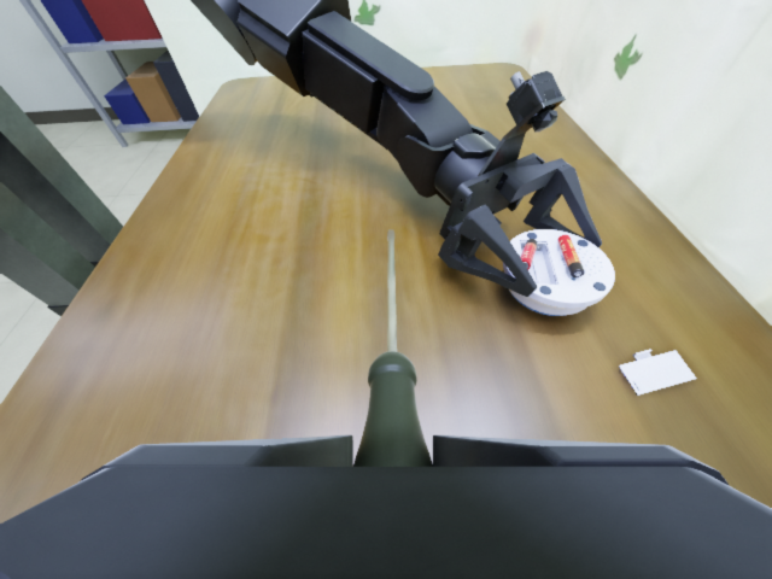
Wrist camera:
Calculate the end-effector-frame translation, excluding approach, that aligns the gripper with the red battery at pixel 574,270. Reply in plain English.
The offset is 15.0 centimetres right and 7.7 centimetres up.
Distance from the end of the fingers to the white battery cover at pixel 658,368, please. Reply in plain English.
25.9 centimetres away.
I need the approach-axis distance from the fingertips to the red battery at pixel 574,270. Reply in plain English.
About 14.6 centimetres, forward only.
